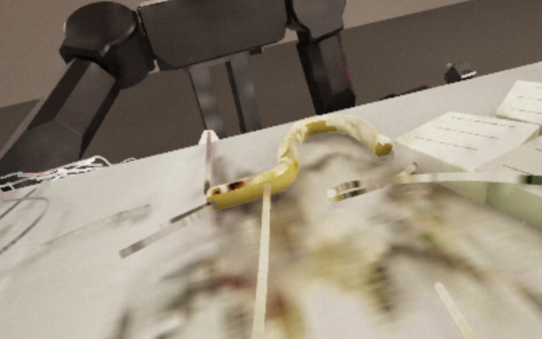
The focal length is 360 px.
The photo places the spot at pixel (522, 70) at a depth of 216 millimetres.
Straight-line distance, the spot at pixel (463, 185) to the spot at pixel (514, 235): 23 millimetres.
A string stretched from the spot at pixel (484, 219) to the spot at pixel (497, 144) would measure 32 millimetres.
